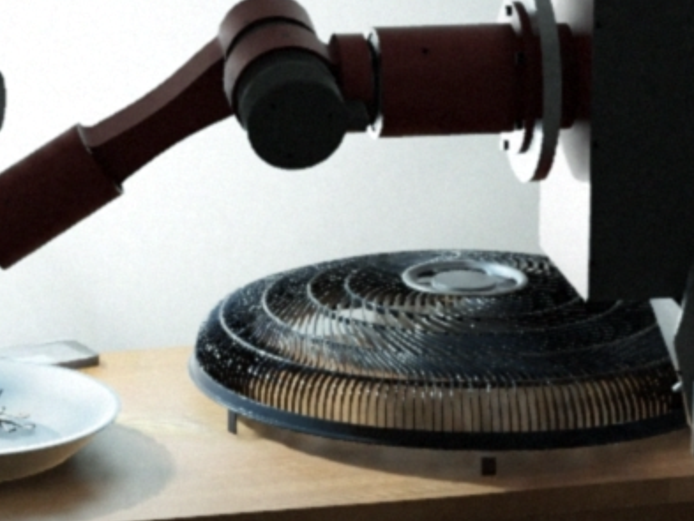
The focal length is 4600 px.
depth at the spot at x=525, y=30	3.8 m.
the black fan at x=491, y=317 distance to camera	4.4 m.
depth at the spot at x=675, y=498	4.3 m.
the spot at x=514, y=267 distance to camera	4.6 m.
the spot at x=339, y=207 to the black fan at x=491, y=317 dist	0.4 m.
range to the spot at x=343, y=422	4.3 m.
sensor-to-spot at x=339, y=207 distance	4.8 m.
Euclidean the spot at x=525, y=30–the spot at x=325, y=308	0.7 m.
